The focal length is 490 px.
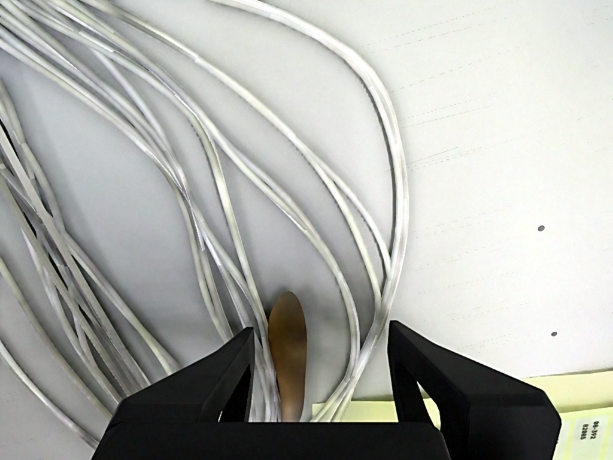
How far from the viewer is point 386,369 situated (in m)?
0.199

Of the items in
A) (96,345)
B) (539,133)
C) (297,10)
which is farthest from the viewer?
(96,345)

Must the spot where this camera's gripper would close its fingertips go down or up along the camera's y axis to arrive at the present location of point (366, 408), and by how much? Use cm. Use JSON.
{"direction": "down", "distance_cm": 3.5}

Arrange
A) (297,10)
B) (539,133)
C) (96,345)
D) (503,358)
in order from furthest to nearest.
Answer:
(503,358)
(96,345)
(539,133)
(297,10)

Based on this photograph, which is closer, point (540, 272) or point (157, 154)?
point (157, 154)

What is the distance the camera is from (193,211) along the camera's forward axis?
15.7cm

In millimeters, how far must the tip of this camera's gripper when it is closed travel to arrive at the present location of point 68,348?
96

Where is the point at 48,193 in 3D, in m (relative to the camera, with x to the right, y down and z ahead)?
(-0.080, -0.011, 0.152)

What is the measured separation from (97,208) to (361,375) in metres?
0.120

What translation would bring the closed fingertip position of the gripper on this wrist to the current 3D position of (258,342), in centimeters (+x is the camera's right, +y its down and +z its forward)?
(-2.4, 0.2, 0.3)

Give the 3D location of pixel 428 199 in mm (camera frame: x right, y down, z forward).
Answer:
(41, -10, 163)

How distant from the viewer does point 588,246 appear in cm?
17.5

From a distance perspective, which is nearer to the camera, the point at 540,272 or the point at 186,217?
the point at 186,217

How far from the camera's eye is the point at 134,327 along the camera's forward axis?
17.9cm

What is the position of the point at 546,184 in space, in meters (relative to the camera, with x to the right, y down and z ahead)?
(0.080, -0.015, 0.162)

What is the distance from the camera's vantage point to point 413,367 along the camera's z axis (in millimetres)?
143

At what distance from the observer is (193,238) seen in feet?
0.531

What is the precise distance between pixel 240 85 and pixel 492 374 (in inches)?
4.00

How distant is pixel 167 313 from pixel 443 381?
0.345ft

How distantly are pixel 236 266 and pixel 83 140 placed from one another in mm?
63

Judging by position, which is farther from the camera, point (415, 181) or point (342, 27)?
point (415, 181)

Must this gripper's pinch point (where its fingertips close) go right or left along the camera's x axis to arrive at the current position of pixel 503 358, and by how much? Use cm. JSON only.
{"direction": "right", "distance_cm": 7.5}

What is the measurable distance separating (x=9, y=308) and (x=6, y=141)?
0.068 m

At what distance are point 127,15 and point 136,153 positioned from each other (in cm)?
3.9

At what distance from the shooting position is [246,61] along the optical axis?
13.9 centimetres

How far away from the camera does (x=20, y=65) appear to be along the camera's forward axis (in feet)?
0.448

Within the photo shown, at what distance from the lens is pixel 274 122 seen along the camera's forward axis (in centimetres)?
14.5
